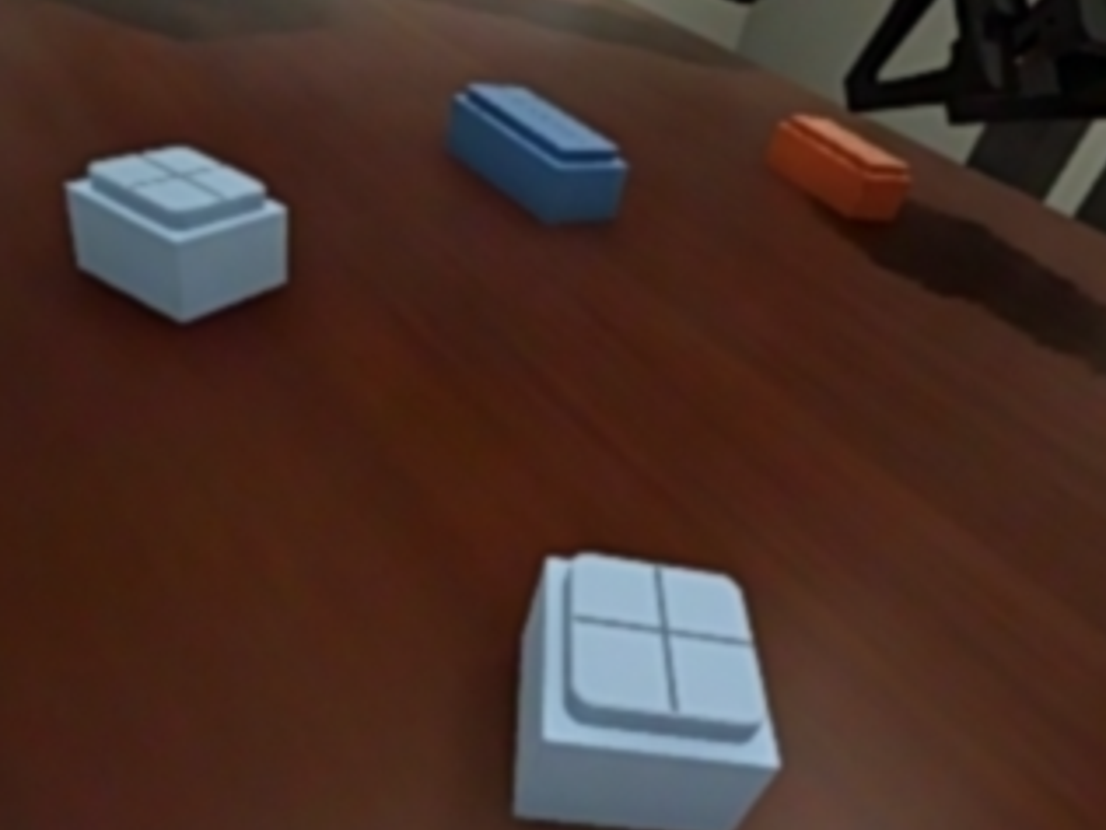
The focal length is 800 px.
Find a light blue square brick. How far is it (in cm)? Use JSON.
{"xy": [194, 211], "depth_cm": 16.7}
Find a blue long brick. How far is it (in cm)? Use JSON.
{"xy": [537, 169], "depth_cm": 26.6}
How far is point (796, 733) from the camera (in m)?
0.132
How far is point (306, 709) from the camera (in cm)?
11.4
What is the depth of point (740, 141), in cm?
41.9
